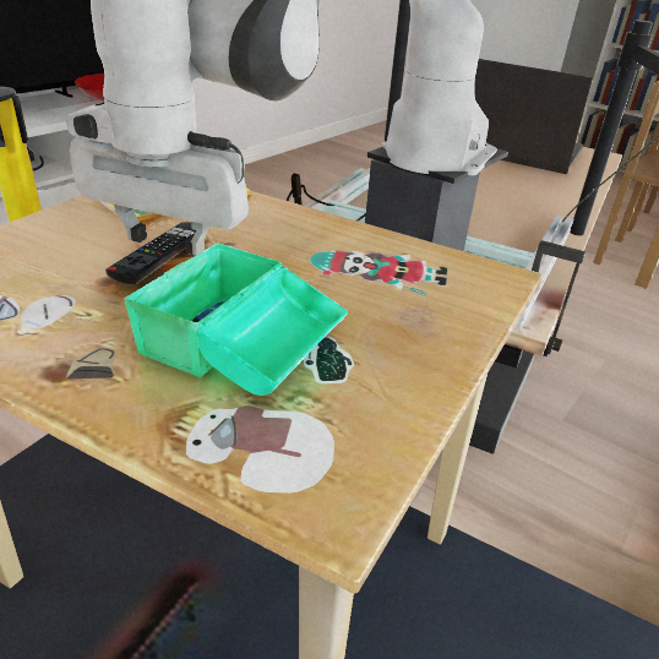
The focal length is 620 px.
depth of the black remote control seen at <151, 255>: 70.0 cm.
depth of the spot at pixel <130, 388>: 53.2 cm.
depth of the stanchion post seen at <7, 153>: 116.0 cm.
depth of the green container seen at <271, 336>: 57.7 cm.
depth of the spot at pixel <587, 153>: 191.0 cm.
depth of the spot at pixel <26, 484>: 105.5 cm.
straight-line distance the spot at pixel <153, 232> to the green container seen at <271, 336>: 29.8 cm.
